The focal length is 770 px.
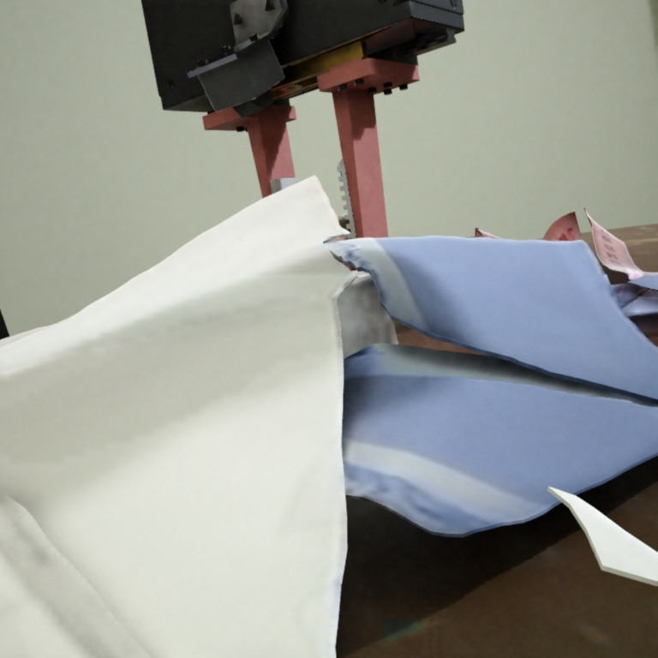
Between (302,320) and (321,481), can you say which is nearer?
(321,481)

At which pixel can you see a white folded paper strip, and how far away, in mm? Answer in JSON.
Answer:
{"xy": [640, 557], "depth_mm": 46}

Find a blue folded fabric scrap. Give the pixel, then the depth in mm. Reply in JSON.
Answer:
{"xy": [443, 439], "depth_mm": 157}

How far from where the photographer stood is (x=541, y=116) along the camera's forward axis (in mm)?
2136

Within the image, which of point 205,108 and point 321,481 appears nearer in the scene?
point 321,481

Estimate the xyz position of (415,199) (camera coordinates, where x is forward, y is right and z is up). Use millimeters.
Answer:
(2044, 230, 346)

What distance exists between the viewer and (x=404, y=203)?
2036 millimetres

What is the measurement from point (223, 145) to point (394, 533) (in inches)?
70.46

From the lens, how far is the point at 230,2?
0.324 m

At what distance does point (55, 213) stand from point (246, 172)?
1.510ft

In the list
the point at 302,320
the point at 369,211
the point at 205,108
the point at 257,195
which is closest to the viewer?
the point at 302,320

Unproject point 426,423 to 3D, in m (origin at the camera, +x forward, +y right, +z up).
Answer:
(0.165, 0.021, -0.020)

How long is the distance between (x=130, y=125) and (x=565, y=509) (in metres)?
1.786

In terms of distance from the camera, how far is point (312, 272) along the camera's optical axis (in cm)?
21.5

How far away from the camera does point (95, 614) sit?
11.7 cm

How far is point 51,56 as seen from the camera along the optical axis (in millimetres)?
1717

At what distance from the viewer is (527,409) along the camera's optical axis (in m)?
0.169

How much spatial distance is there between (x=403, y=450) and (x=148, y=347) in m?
0.074

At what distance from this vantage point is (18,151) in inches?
67.70

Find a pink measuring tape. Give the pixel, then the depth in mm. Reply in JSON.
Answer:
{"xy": [605, 248], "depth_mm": 349}
